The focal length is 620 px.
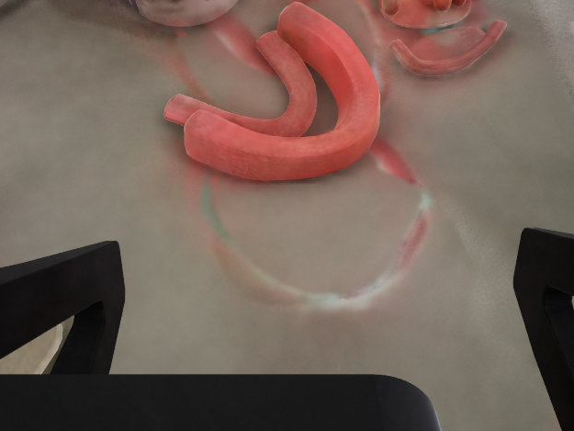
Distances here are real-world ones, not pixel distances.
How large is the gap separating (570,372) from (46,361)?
143 millimetres

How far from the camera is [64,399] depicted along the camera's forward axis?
0.050m

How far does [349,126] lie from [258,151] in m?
0.031

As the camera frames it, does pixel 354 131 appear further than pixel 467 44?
No

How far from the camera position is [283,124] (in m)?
0.216

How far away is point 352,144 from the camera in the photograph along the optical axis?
0.660ft

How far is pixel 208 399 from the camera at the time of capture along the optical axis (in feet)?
0.164

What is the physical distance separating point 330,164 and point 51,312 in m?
0.124

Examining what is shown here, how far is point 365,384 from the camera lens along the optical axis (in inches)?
1.99

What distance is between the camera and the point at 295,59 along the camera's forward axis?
22.7cm

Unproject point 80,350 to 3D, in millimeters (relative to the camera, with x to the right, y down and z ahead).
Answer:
(-38, 25, 116)

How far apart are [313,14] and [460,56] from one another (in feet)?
0.184

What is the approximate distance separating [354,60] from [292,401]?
17.9 centimetres

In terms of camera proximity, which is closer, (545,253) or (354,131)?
(545,253)

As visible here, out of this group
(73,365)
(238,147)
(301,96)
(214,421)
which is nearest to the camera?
(214,421)

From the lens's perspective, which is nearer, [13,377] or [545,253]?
[13,377]

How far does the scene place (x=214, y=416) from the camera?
0.161 ft

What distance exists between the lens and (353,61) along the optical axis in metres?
0.214

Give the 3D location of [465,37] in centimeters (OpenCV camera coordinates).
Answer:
(6.8, -6.8, 23.5)

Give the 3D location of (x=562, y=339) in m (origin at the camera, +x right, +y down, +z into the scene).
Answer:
(0.051, 0.023, 0.114)

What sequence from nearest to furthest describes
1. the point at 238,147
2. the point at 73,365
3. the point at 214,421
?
the point at 214,421 < the point at 73,365 < the point at 238,147

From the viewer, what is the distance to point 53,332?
18.6 cm
